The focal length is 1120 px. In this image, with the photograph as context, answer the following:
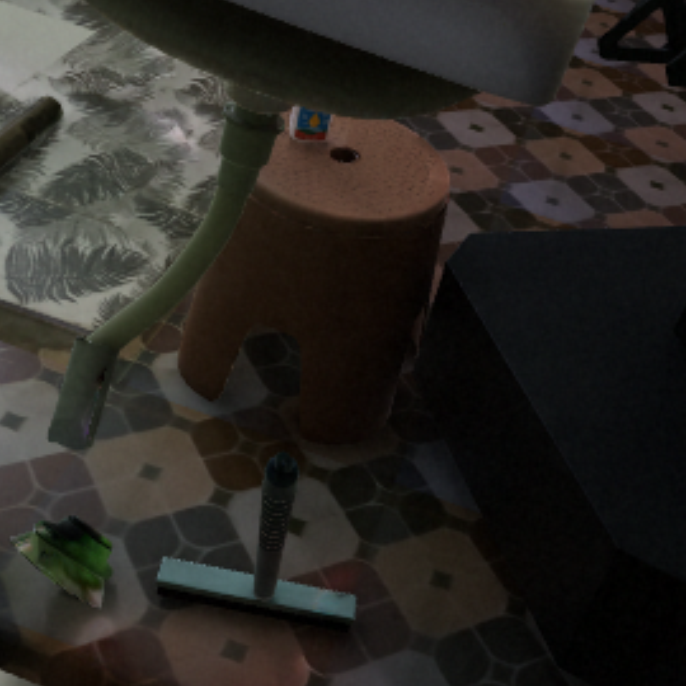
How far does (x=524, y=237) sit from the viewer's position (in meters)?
1.579

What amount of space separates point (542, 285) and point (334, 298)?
0.290 m

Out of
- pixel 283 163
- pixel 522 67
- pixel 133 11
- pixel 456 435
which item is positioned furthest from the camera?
pixel 456 435

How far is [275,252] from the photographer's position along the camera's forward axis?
4.594 feet

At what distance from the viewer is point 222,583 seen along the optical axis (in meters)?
1.316

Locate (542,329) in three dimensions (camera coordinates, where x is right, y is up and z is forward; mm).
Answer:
(254, 18, 1426)

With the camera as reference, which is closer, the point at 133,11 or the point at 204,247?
the point at 133,11

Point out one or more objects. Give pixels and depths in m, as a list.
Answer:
- white sink (344, 8): 0.692 m
- sink drain pipe (240, 168): 0.906 m
- dark rod (3, 146): 1.832 m
- grey drain pipe (92, 374): 0.990 m

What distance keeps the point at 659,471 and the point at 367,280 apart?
0.417m

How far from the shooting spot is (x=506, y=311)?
1.440 metres

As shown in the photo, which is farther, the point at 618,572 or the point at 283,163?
the point at 283,163

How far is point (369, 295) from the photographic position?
1423 mm

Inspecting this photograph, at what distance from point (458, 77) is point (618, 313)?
2.784ft

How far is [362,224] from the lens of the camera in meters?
1.360

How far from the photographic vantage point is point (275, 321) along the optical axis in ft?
4.784

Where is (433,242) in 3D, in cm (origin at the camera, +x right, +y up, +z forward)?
(11.8, 13.2, 145.9)

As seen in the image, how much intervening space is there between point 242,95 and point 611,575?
2.157 ft

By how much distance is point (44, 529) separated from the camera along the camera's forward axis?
1.173 meters
